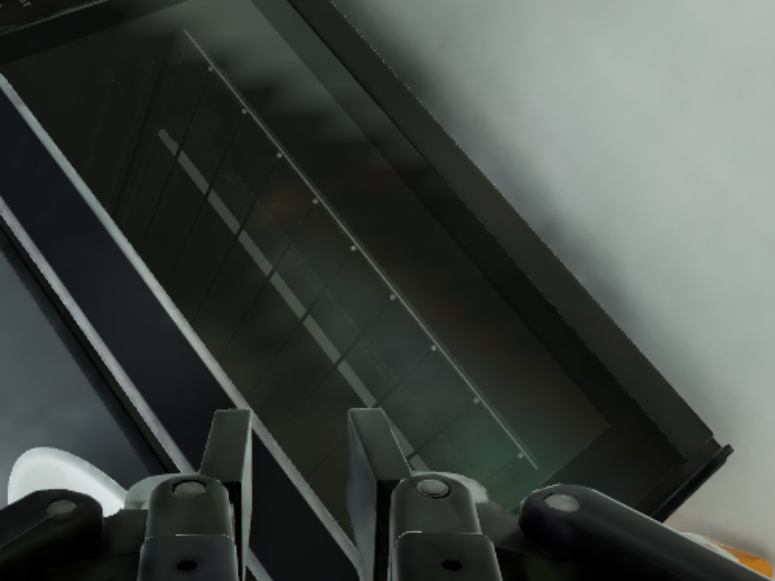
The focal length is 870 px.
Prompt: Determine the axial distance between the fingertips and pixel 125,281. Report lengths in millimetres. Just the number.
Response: 80

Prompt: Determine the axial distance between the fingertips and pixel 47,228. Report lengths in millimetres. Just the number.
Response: 87

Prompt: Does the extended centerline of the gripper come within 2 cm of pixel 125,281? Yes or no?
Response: No

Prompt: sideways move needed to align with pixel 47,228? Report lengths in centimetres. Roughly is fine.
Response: left by 7

